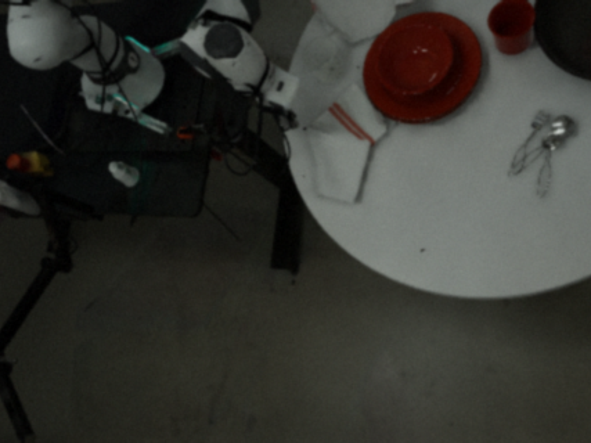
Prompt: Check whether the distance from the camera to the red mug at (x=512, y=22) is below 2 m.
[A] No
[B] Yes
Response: B

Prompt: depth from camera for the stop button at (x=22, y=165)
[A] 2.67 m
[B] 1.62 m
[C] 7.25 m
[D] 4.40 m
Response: B

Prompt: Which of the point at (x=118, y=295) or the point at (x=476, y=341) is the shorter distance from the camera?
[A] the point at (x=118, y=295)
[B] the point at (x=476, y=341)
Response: B

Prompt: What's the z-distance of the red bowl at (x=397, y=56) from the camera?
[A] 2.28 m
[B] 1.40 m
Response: B

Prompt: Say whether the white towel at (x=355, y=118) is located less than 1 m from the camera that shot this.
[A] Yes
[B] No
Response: B

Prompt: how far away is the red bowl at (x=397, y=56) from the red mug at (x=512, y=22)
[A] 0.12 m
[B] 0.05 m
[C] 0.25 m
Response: C

